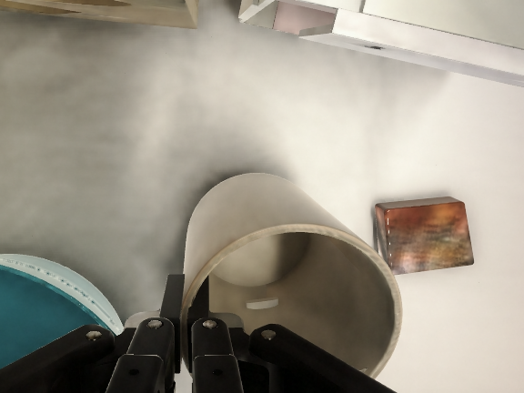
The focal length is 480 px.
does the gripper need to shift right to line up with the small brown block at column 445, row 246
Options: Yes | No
Yes
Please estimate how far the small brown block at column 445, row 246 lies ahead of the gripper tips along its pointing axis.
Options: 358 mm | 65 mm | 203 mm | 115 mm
65 mm
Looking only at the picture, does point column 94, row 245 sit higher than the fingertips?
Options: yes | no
yes
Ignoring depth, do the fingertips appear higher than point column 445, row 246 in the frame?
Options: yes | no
no
